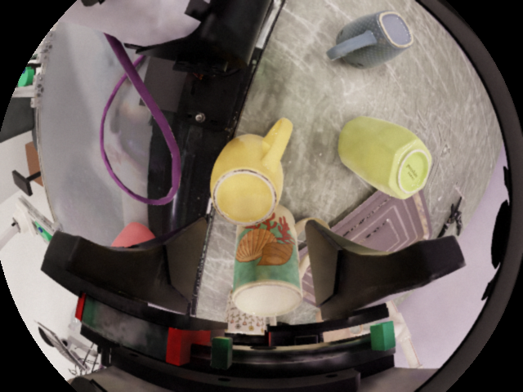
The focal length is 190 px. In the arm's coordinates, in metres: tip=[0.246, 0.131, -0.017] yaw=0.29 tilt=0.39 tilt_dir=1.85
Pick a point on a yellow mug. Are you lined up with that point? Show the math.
Yellow mug: pixel (235, 183)
Where the gripper would land: (255, 203)
Gap right in the image ~ -0.016 m
Gap up in the image ~ 0.019 m
Image right, in the arm's axes = (cos(yaw), sin(yaw)) = (cos(0.29), sin(0.29)) = (0.958, 0.286)
Image up, in the arm's axes = (-sin(yaw), cos(yaw)) = (-0.286, 0.958)
Move = gap right * image right + gap up * image up = -0.016 * (0.958, 0.286) + 0.019 * (-0.286, 0.958) = (-0.021, 0.014) m
Target = tip + move = (0.246, 0.131) + (-0.021, 0.014) = (0.225, 0.145) m
Distance to move = sqrt((-0.021)**2 + 0.014**2) = 0.025 m
Lined up (within 0.02 m)? 0.025 >= 0.02, so no
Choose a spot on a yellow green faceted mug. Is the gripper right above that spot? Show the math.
Yellow green faceted mug: pixel (391, 155)
Where the gripper would land: (255, 203)
Gap right in the image ~ 0.121 m
Gap up in the image ~ 0.051 m
Image right, in the arm's axes = (cos(yaw), sin(yaw)) = (cos(0.29), sin(0.29)) = (0.958, 0.286)
Image up, in the arm's axes = (-sin(yaw), cos(yaw)) = (-0.286, 0.958)
Move = gap right * image right + gap up * image up = 0.121 * (0.958, 0.286) + 0.051 * (-0.286, 0.958) = (0.101, 0.083) m
Target = tip + move = (0.246, 0.131) + (0.101, 0.083) = (0.347, 0.214) m
Distance to move = sqrt(0.101**2 + 0.083**2) = 0.131 m
Lined up (within 0.02 m)? 0.131 >= 0.02, so no
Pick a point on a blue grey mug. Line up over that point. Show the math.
Blue grey mug: pixel (371, 38)
Where the gripper would land: (255, 203)
Gap right in the image ~ 0.111 m
Gap up in the image ~ 0.166 m
Image right, in the arm's axes = (cos(yaw), sin(yaw)) = (cos(0.29), sin(0.29)) = (0.958, 0.286)
Image up, in the arm's axes = (-sin(yaw), cos(yaw)) = (-0.286, 0.958)
Move = gap right * image right + gap up * image up = 0.111 * (0.958, 0.286) + 0.166 * (-0.286, 0.958) = (0.059, 0.191) m
Target = tip + move = (0.246, 0.131) + (0.059, 0.191) = (0.305, 0.322) m
Distance to move = sqrt(0.059**2 + 0.191**2) = 0.200 m
Lined up before moving (within 0.02 m)? 0.200 >= 0.02, so no
